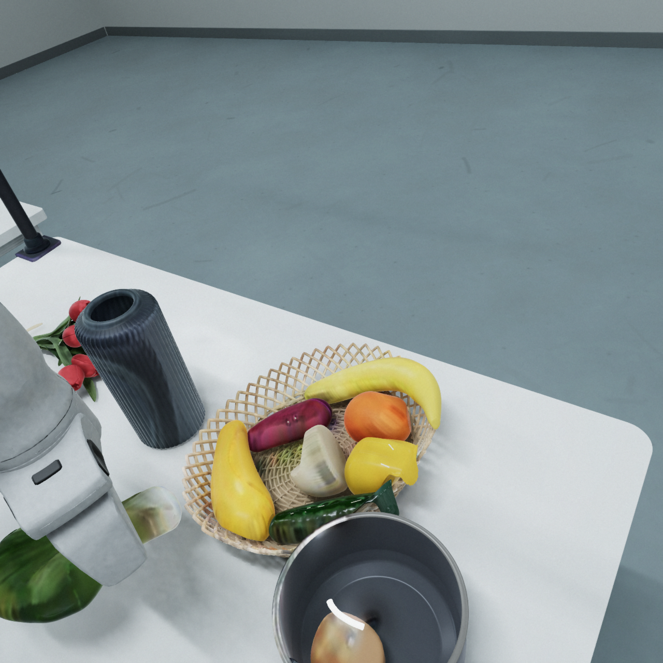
depth from camera for the spot at column 251, row 292
Use inches. Just the number. -> 88.3
More than 10 inches between the camera and the yellow banana @ column 408, row 374? Write 1 for yes and 0 for no. -> 1
Checking: how far is the dark grey ribbed vase @ column 170, row 404 from my camera right now, in inches? Just the number. -> 27.2
What's the range from the camera to the purple-red elongated produce @ column 292, row 418, in inches? Just the number. -> 26.8
I need the actual distance from the tan wicker basket @ column 233, row 539 to the yellow banana @ column 408, row 374, not the on-screen one. Use inches. Just the number. -> 10.2
What's the camera depth reading for the spot at column 547, row 640, in inches? Just the number. -> 19.9
Identify the one closer to the camera: the tan wicker basket @ column 233, row 539 or the spot at column 449, row 341. -> tan wicker basket @ column 233, row 539
What's the camera depth reading for the spot at column 617, row 512, in inches? Just the number. -> 22.9
